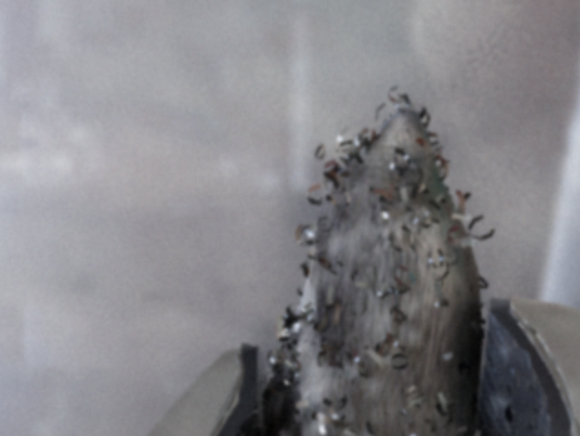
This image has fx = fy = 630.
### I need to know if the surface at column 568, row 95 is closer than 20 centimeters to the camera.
yep

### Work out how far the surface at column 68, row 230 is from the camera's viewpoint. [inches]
About 5.7 inches from the camera.

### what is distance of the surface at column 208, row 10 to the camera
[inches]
5.3 inches or so.

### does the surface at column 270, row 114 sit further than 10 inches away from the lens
nope

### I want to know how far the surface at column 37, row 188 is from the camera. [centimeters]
Maybe 14.5 centimeters.

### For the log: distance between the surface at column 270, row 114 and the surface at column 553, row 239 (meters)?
approx 0.066 meters

